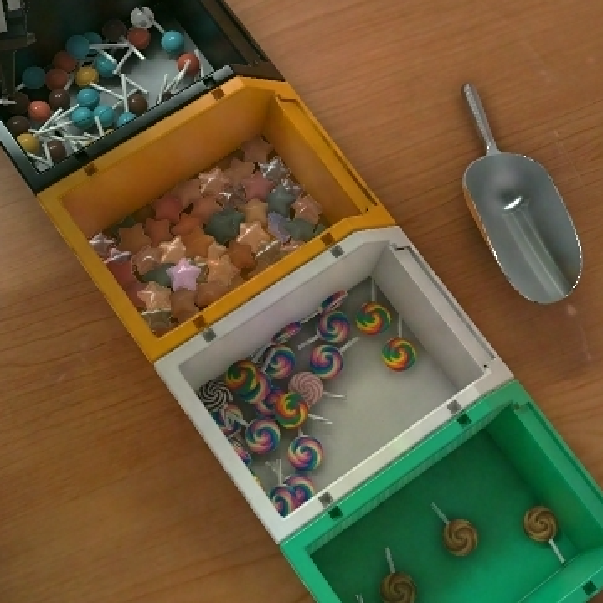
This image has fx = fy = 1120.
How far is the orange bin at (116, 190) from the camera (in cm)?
68.1
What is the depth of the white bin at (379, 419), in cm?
63.1
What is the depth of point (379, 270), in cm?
71.0
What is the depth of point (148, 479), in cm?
67.8
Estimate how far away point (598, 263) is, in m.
0.750
